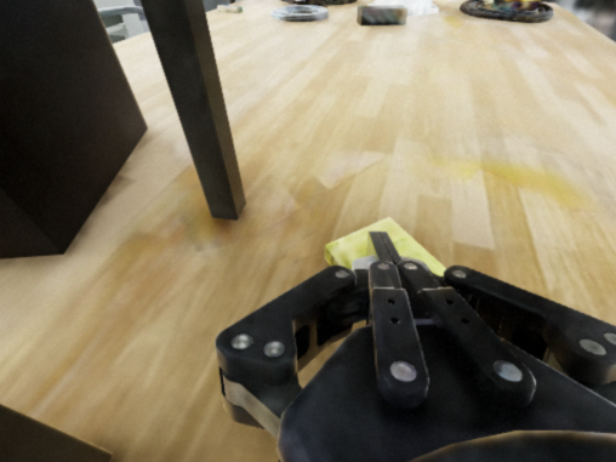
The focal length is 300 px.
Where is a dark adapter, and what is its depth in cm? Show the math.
Pixel: (382, 12)
Edges: (356, 16), (407, 14)
Apparent span = √((407 - 356)² + (16 - 14)²) = 51 px
Real span ≈ 11.1 cm
Depth = focal length · real span / apparent span = 300 · 11.1 / 51 = 65.3 cm
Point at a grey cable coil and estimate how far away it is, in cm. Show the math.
Pixel: (296, 17)
Edges: (270, 13), (328, 13)
Apparent span = 328 - 270 = 58 px
Real span ≈ 13.5 cm
Depth = focal length · real span / apparent span = 300 · 13.5 / 58 = 69.8 cm
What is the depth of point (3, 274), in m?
0.18
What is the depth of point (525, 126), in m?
0.33
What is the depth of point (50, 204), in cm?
18.3
